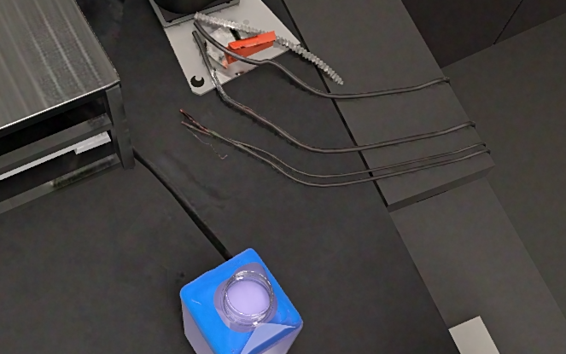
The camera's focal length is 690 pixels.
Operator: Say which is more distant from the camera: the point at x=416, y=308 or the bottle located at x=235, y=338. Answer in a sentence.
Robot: Out of the point at x=416, y=308 and the bottle located at x=235, y=338, the one further from the camera is the point at x=416, y=308.
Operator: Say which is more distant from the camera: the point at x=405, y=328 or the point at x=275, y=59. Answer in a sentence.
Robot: Out of the point at x=405, y=328 and the point at x=275, y=59, the one further from the camera is the point at x=275, y=59.
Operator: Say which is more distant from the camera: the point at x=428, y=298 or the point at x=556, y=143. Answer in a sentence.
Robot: Out of the point at x=428, y=298 and the point at x=556, y=143, the one further from the camera is the point at x=556, y=143.
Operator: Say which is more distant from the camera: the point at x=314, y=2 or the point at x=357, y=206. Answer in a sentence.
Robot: Out of the point at x=314, y=2 and the point at x=357, y=206, the one further from the camera is the point at x=314, y=2.
